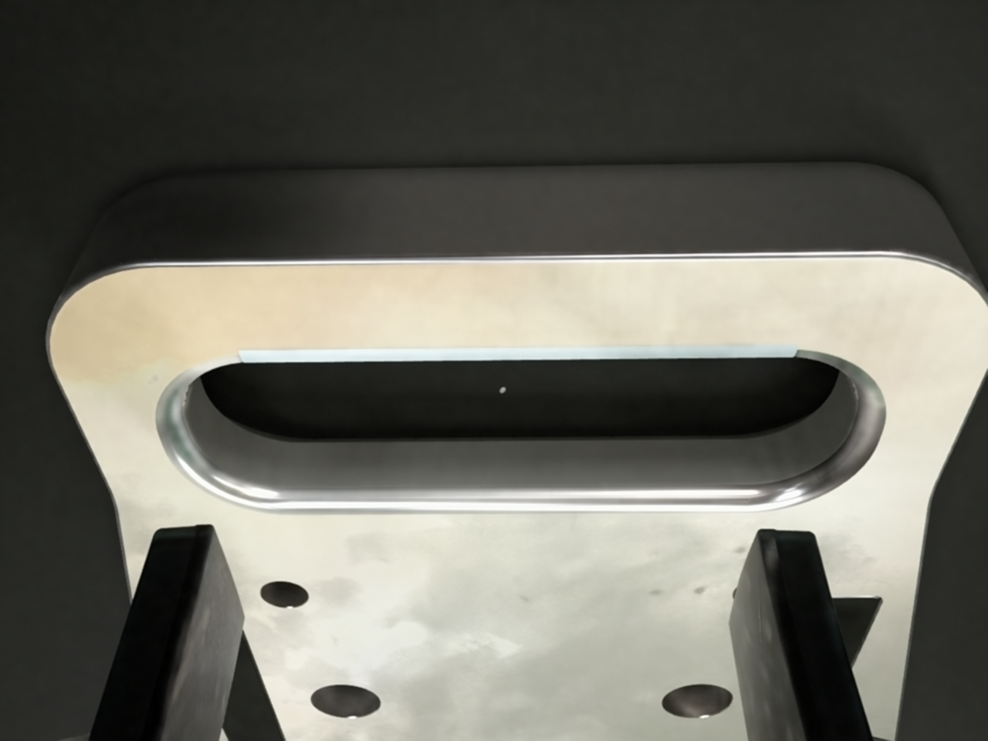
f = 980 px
Q: need to line the fingers up with the surface at <675, 7>, which way, left or right?
A: Right
Q: Is the gripper pointing at the surface at <637, 168> tightly enough, meaning within 20 millimeters?
A: No
Q: How far should you strafe to line up with the surface at <120, 431>?
A: Left 52 millimeters
Q: Does the TCP fall short of the surface at <637, 168> after 50 millimeters along its heading?
A: No
Q: What is the depth gap between the gripper fingertips and the surface at <675, 7>, along the approach direction only?
A: ~35 millimeters
Q: how far do the fingers have to go forward to get to the surface at <120, 431>
A: ~16 millimeters
